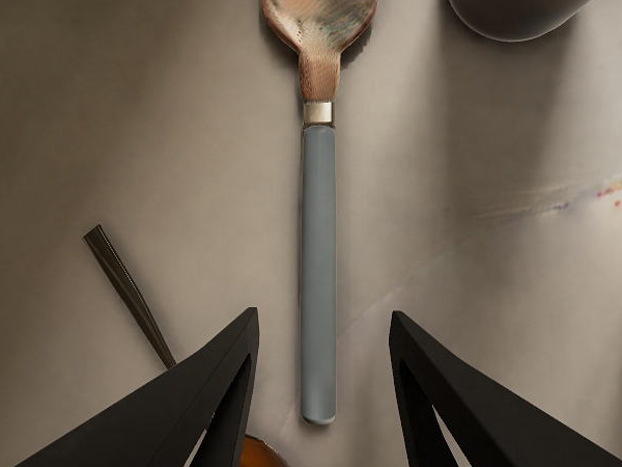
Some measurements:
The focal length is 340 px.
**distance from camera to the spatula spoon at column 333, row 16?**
14.4 cm

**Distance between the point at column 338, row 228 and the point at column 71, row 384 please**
14.6 cm

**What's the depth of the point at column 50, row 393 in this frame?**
15.8 cm

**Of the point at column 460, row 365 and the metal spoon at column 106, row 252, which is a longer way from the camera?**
the metal spoon at column 106, row 252

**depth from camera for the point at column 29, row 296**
15.7 cm

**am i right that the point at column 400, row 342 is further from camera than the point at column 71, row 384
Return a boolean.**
false

